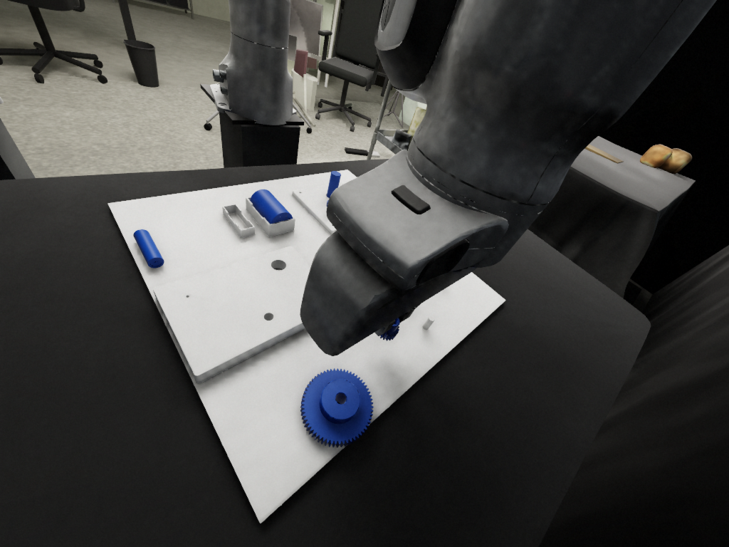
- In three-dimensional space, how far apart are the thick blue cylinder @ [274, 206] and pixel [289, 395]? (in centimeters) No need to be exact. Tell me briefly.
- Close to 24 cm.
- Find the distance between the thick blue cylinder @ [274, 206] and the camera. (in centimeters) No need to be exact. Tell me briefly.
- Approximately 37 cm.
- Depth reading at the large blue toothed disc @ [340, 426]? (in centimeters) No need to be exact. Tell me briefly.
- The depth is 23 cm.
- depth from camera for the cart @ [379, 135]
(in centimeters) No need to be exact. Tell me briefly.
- Somewhere near 165 cm.
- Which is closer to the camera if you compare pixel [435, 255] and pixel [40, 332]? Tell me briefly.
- pixel [435, 255]
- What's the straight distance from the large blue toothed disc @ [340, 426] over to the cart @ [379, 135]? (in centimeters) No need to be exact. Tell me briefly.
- The distance is about 170 cm.
